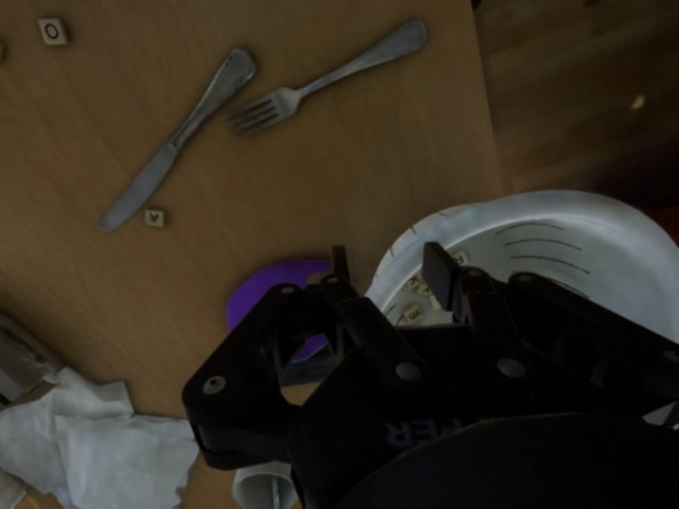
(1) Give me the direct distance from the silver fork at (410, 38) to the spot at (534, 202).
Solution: 203 mm.
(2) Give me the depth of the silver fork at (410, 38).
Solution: 289 mm.
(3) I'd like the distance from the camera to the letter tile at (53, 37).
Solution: 279 mm.
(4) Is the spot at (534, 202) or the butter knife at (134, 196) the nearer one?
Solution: The spot at (534, 202).
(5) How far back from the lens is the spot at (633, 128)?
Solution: 1071 mm.
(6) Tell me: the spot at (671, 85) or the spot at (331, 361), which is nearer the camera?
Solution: The spot at (331, 361).
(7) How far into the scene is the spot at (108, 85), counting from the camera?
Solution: 300 mm.
